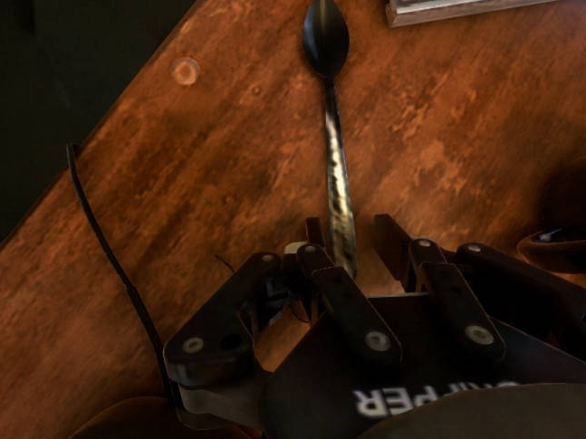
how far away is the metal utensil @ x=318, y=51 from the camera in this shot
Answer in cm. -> 19.1 cm
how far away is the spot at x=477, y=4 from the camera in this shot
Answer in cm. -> 18.6 cm
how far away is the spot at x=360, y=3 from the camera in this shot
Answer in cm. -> 19.7 cm
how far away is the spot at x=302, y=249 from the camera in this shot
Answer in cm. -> 12.4 cm
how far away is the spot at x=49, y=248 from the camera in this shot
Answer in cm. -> 18.0 cm
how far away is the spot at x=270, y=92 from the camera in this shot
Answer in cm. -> 19.1 cm
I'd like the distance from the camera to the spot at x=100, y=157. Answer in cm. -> 18.5 cm
